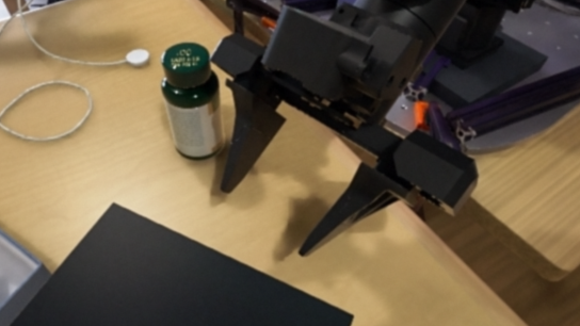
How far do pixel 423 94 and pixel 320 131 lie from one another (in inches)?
5.90

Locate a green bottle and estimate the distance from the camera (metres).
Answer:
(205, 127), 0.368 metres

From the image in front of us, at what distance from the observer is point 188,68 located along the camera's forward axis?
0.32 metres

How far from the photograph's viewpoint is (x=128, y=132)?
0.42m

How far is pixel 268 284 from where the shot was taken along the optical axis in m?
0.21

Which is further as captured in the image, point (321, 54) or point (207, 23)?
point (207, 23)

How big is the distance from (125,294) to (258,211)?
0.577 ft

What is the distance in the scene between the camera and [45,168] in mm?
384

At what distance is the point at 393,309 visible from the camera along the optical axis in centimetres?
32.3

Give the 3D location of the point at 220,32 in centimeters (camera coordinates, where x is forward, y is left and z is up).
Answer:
(54.0, 9.4, 17.0)

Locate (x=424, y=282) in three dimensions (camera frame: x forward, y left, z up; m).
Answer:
(0.339, -0.102, -0.094)

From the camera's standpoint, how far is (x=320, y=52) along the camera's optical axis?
0.665ft

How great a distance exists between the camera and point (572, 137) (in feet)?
1.65

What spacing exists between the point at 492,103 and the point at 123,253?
1.369 ft

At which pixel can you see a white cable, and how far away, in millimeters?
[141, 59], 488 millimeters

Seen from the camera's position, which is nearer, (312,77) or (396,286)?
(312,77)

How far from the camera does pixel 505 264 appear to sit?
1.22 meters

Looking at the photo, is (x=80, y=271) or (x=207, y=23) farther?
(x=207, y=23)

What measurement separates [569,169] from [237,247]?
0.36 meters
